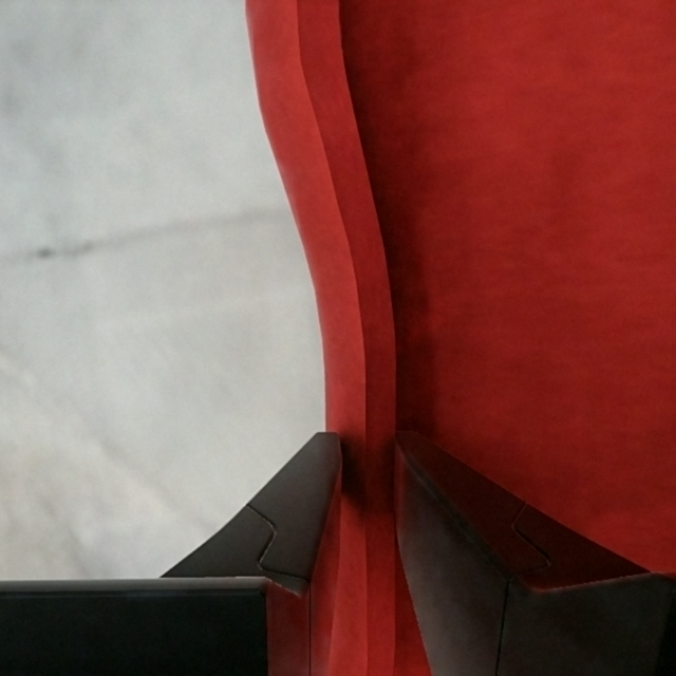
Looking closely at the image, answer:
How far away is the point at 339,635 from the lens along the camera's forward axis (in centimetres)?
11.4

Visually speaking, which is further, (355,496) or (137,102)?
(137,102)

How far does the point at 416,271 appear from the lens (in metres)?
0.120

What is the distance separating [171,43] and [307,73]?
7.08 inches

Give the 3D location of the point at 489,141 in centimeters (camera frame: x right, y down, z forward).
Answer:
(2.7, -3.5, 10.8)

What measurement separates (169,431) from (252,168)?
11.4cm

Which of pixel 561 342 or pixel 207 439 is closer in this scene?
pixel 561 342

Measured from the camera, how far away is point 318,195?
9.7 centimetres

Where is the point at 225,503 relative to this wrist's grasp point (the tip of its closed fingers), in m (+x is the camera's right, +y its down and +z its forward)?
(-0.050, 0.046, 0.139)

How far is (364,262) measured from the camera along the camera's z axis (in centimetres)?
9.9

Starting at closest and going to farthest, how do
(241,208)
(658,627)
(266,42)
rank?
(658,627), (266,42), (241,208)

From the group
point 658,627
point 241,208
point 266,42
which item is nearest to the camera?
point 658,627

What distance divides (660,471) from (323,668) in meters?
0.064

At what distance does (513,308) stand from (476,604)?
0.059 meters

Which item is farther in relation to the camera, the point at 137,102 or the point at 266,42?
the point at 137,102

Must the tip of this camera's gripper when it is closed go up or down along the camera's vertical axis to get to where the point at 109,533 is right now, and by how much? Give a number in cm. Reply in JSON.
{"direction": "down", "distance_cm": 6.5}

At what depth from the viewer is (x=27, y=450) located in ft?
0.920

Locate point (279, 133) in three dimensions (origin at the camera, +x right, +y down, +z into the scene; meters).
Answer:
(-0.009, -0.033, 0.097)

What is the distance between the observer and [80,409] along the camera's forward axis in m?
0.269

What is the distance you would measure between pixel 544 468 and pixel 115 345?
0.201m

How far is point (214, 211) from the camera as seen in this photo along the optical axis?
24.0 cm

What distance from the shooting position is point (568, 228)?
10.5 cm

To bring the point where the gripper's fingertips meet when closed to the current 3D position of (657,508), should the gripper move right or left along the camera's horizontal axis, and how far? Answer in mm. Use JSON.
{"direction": "right", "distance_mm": 50}

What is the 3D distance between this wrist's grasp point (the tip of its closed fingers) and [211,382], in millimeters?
147

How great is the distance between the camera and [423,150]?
0.114 m

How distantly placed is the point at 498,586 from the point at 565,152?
0.073m

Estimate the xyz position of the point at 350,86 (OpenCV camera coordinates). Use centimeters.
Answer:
(0.2, -4.7, 11.4)
